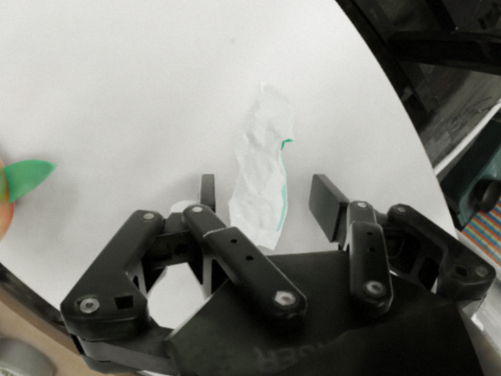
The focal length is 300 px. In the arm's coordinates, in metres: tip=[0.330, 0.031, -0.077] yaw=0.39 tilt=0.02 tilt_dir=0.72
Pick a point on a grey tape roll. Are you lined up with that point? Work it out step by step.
Grey tape roll: at (29, 367)
Spot straight below the gripper: (260, 182)
Error right in the picture ≈ -0.290 m
Error up in the picture ≈ -0.323 m
Picture right, in the arm's axes = (cos(yaw), sin(yaw)) = (cos(0.39), sin(0.39)) = (0.925, 0.380)
Picture up, in the arm's axes = (-sin(yaw), cos(yaw)) = (-0.380, 0.925)
Move = error right * picture right + error up * picture up = -0.290 * (0.925, 0.380) + (-0.323) * (-0.380, 0.925) = (-0.146, -0.409) m
Goal = tip + move = (0.330, 0.031) + (-0.146, -0.409) = (0.184, -0.378) m
Length of the move = sqrt((-0.146)^2 + (-0.409)^2) = 0.434 m
Lined up (within 0.02 m)? 0.434 >= 0.02, so no
